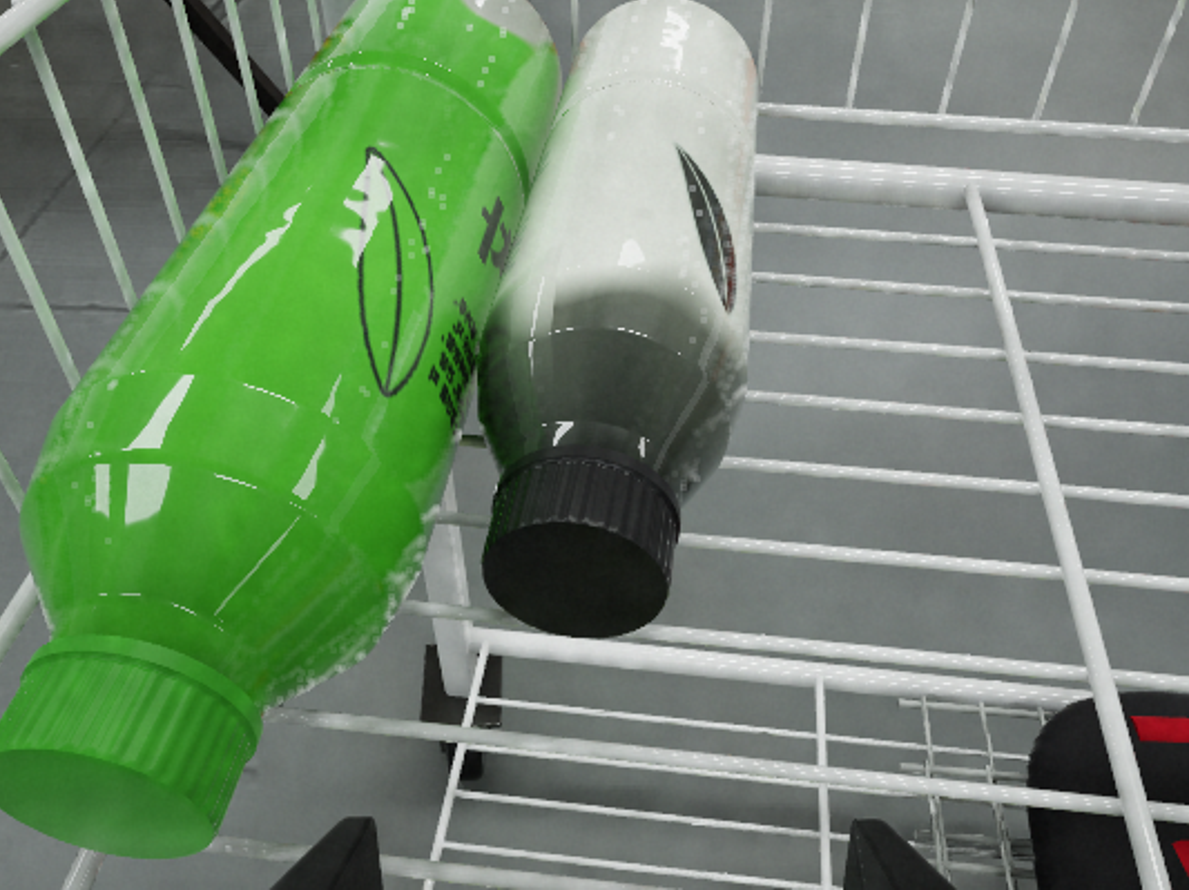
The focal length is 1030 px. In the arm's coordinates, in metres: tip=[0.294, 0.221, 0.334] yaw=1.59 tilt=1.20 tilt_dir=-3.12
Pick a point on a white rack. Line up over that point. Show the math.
White rack: at (460, 705)
Spot straight below the gripper: below the picture
Offset right in the picture ≈ -0.074 m
Offset up in the picture ≈ 0.235 m
Picture right, in the arm's axes = (cos(yaw), sin(yaw)) = (cos(1.59), sin(1.59)) = (-0.019, 1.000)
Picture up, in the arm's axes = (-sin(yaw), cos(yaw)) = (-1.000, -0.019)
Move = offset right · picture right + offset up · picture up = -0.074 · (-0.019, 1.000) + 0.235 · (-1.000, -0.019) = (-0.234, -0.078) m
Goal = tip + move = (0.294, 0.221) + (-0.234, -0.078) = (0.060, 0.143) m
Distance to move = √((-0.234)² + (-0.078)²) = 0.247 m
Lined up before the move (within 0.02 m)? 0.247 ≥ 0.02, so no
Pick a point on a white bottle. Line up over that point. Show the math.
White bottle: at (645, 331)
Spot straight below the gripper: below the picture
Offset right in the picture ≈ 0.005 m
Offset up in the picture ≈ 0.095 m
Picture right, in the arm's axes = (cos(yaw), sin(yaw)) = (cos(1.59), sin(1.59)) = (-0.019, 1.000)
Picture up, in the arm's axes = (-sin(yaw), cos(yaw)) = (-1.000, -0.019)
Move = offset right · picture right + offset up · picture up = 0.005 · (-0.019, 1.000) + 0.095 · (-1.000, -0.019) = (-0.095, 0.003) m
Goal = tip + move = (0.294, 0.221) + (-0.095, 0.003) = (0.199, 0.224) m
Distance to move = √((-0.095)² + 0.003²) = 0.095 m
Lined up before the move (within 0.02 m)? 0.095 ≥ 0.02, so no
